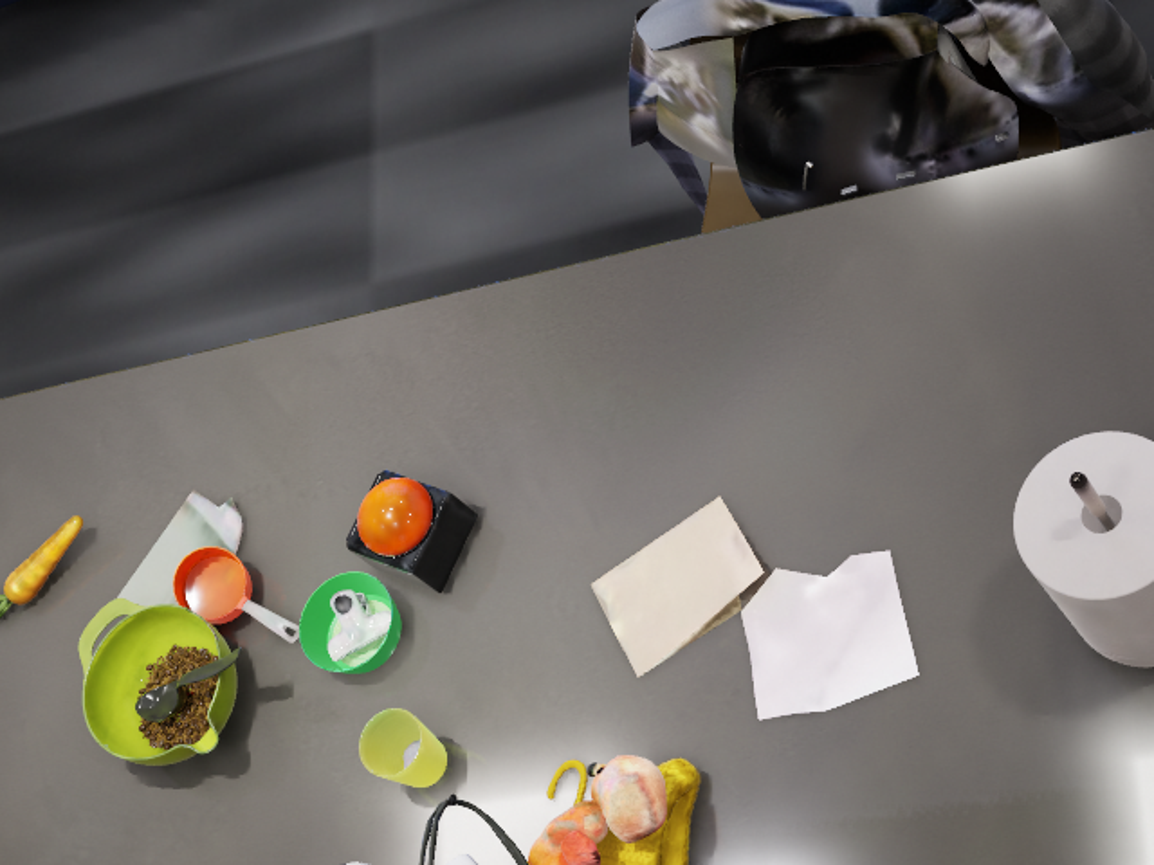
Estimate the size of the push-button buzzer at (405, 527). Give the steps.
Physical size ≈ 13.2 cm
Edge pixels: (360, 506), (461, 553)
Size in the image = √((461 − 360)² + (553 − 506)²) = 111 px
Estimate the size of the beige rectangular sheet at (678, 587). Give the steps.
Physical size ≈ 17.5 cm
Edge pixels: (614, 630), (746, 542)
Size in the image = √((746 − 614)² + (630 − 542)²) = 159 px
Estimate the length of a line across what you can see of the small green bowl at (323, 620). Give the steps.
Physical size ≈ 12.3 cm
Edge pixels: (299, 622), (402, 622)
Size in the image = 402 − 299 = 103 px
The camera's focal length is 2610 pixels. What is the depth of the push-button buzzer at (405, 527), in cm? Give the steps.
Depth = focal length × physical size / size in the image = 2610 × 13.2 / 111 = 310.4 cm
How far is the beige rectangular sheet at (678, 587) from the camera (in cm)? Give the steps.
Depth = focal length × physical size / size in the image = 2610 × 17.5 / 159 = 287.3 cm
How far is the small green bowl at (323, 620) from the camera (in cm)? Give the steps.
Depth = focal length × physical size / size in the image = 2610 × 12.3 / 103 = 311.7 cm
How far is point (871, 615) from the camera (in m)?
2.721
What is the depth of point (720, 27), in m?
2.935
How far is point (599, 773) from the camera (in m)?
2.685
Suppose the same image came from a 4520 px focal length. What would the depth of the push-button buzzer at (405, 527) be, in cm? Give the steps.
Depth = focal length × physical size / size in the image = 4520 × 13.2 / 111 = 537.5 cm
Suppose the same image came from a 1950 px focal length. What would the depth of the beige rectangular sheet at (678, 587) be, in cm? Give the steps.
Depth = focal length × physical size / size in the image = 1950 × 17.5 / 159 = 214.6 cm
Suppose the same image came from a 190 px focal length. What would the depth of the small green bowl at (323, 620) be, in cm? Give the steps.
Depth = focal length × physical size / size in the image = 190 × 12.3 / 103 = 22.7 cm
